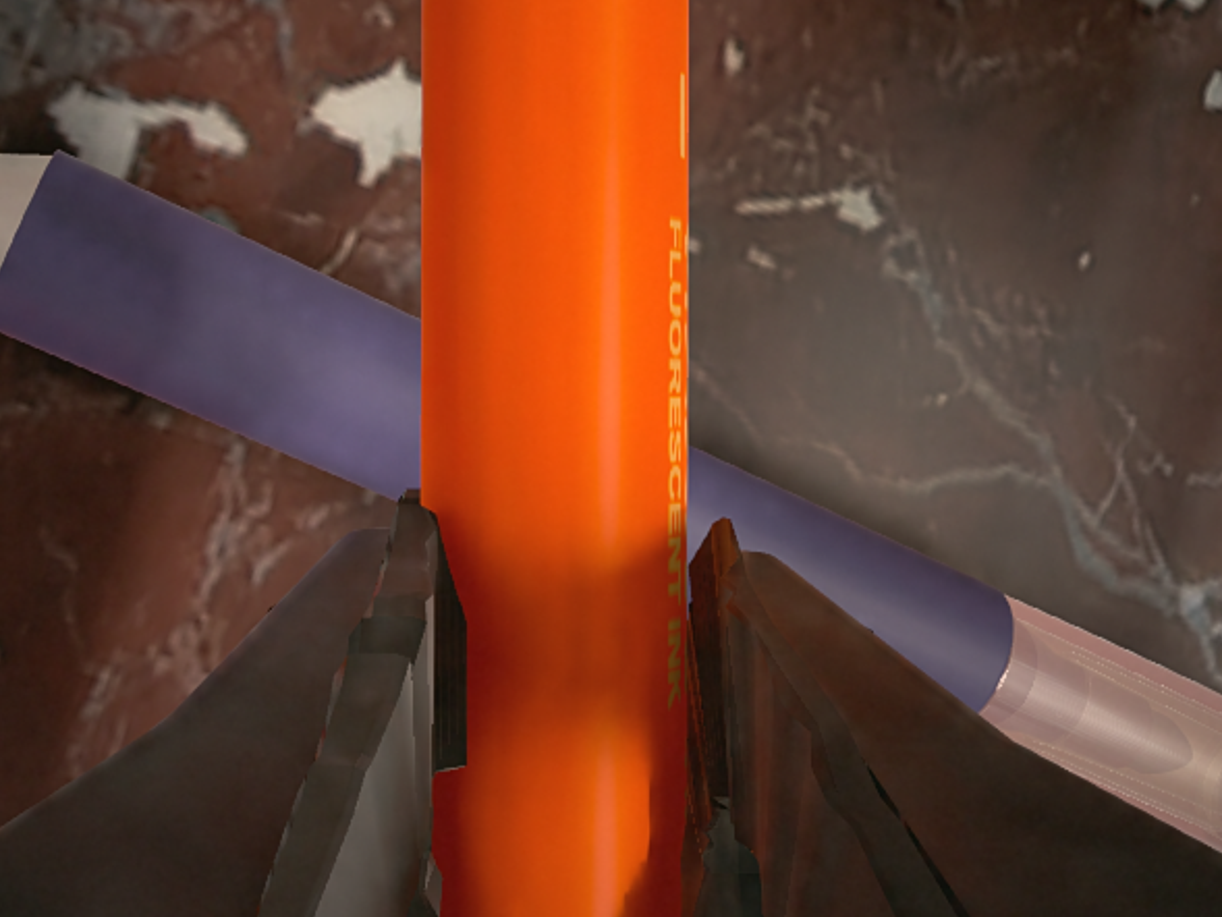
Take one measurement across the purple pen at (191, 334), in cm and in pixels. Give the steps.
Actual span ≈ 1.5 cm
Endpoints: (162, 402), (235, 232)
Apparent span = √((235 − 162)² + (402 − 232)²) = 185 px
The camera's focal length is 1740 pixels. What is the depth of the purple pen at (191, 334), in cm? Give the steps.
Distance = focal length × actual span ÷ apparent span = 1740 × 1.5 ÷ 185 = 14.1 cm
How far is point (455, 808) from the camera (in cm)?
9.3
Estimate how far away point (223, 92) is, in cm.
15.1
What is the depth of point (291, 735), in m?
0.06
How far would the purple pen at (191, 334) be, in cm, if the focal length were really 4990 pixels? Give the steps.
Distance = focal length × actual span ÷ apparent span = 4990 × 1.5 ÷ 185 = 40.5 cm
